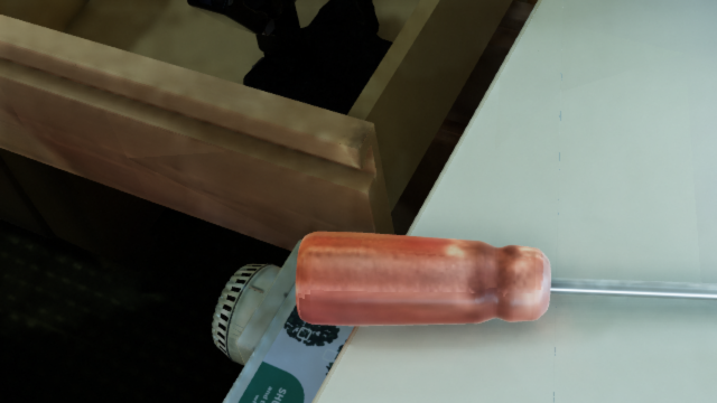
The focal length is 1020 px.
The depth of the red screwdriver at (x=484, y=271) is 0.35 metres.
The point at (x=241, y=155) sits 0.63 metres from the camera.
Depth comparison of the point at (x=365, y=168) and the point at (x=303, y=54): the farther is the point at (x=303, y=54).
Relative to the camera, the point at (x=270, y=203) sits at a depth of 0.66 metres.
